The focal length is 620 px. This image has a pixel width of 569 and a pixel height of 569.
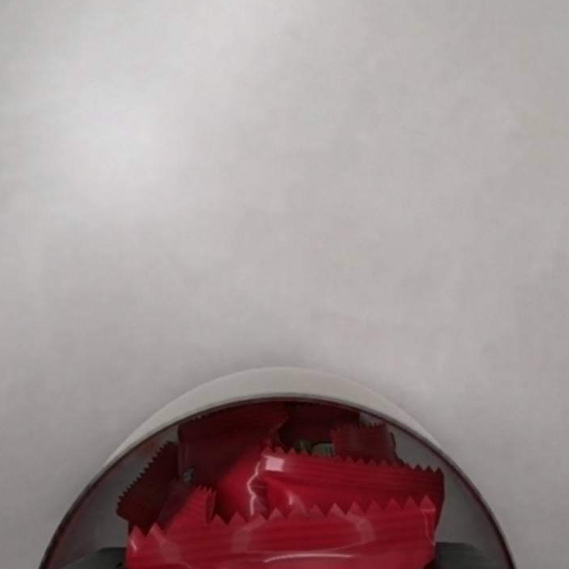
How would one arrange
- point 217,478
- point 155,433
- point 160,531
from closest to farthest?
point 160,531, point 155,433, point 217,478

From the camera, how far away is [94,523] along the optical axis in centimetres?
10.9

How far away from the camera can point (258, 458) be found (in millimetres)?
103

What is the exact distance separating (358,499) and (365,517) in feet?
0.121

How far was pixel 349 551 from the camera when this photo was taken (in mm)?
59

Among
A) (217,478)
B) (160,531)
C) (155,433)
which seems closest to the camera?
(160,531)

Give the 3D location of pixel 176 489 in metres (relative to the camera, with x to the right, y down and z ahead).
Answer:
(-0.019, 0.037, 0.108)

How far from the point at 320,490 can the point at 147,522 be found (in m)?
0.034

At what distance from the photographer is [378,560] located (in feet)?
0.191

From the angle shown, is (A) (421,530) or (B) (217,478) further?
(B) (217,478)

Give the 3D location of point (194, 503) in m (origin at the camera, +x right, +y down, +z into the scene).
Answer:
(-0.014, 0.035, 0.096)

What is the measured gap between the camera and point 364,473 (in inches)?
3.88

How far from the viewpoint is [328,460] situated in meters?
0.098

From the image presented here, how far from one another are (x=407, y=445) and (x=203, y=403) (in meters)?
0.066

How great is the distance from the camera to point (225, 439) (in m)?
0.112

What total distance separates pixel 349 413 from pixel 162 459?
41 millimetres

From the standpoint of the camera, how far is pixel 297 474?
9.6 centimetres

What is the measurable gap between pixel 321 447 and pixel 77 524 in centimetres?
4.9

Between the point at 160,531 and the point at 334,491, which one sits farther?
the point at 334,491

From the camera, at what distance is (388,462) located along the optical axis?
112 millimetres

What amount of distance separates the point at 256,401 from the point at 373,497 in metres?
0.030

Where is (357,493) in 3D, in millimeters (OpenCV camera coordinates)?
(12, 34, 96)

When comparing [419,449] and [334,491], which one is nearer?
[334,491]
